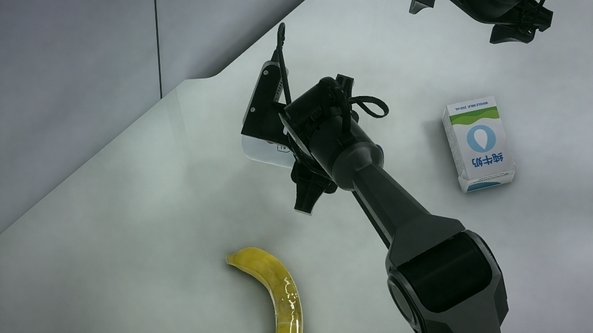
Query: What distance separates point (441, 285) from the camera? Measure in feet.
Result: 5.3 feet
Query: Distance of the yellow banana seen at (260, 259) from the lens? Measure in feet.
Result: 6.8 feet
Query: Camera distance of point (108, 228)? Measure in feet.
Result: 6.9 feet
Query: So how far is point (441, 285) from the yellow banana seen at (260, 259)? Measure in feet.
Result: 1.6 feet
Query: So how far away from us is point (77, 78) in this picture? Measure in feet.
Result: 6.3 feet
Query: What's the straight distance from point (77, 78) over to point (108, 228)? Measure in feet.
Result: 0.8 feet
